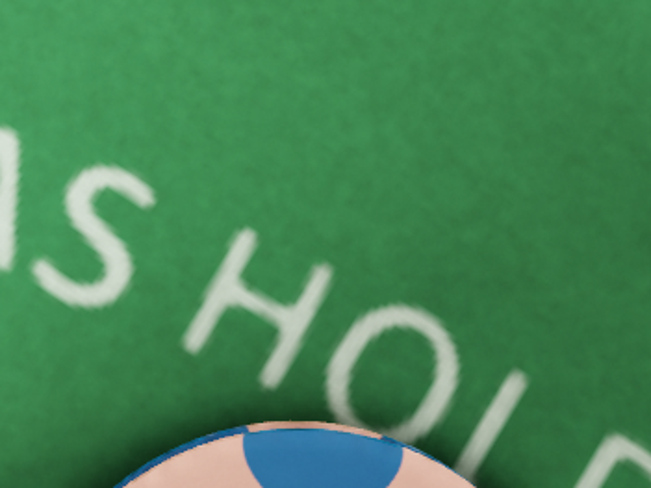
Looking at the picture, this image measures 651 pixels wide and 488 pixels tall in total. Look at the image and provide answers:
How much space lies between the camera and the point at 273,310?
0.368 feet

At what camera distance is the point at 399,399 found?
11.1 cm

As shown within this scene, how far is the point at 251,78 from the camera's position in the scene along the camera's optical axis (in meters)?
0.114

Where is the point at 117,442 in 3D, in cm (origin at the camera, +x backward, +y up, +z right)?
(-11.0, -1.4, -1.5)

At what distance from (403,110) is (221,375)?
2.4 cm

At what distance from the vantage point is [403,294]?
112 mm

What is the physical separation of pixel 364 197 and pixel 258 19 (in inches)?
0.62

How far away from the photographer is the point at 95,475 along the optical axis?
0.110m

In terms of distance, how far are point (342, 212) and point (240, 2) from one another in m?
0.018

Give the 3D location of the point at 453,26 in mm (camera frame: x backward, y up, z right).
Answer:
(-115, 16, 10)

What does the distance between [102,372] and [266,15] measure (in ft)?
0.095

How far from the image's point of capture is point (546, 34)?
116 mm

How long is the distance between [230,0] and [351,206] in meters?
0.018

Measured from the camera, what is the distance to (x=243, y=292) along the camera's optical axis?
11.2 centimetres

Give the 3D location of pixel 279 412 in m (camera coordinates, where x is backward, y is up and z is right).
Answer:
(-0.111, -0.012, -0.003)

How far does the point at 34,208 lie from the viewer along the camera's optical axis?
0.113 metres

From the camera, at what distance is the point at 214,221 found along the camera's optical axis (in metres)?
0.113
